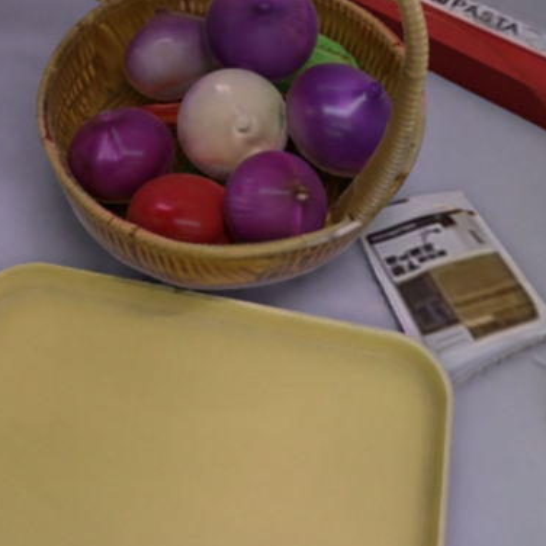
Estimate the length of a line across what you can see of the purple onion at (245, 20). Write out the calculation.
Actual span ≈ 8.0 cm
Endpoints: (206, 10), (317, 40)
Span in pixels = √((317 - 206)² + (40 - 10)²) = 115 px
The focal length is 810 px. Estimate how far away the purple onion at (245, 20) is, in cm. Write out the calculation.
Depth = focal length · actual span / span in pixels = 810 · 8.0 / 115 = 56.3 cm
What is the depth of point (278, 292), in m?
0.551
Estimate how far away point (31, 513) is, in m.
0.453
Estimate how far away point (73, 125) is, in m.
0.596
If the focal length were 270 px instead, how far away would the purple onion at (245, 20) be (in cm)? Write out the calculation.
Depth = focal length · actual span / span in pixels = 270 · 8.0 / 115 = 18.8 cm
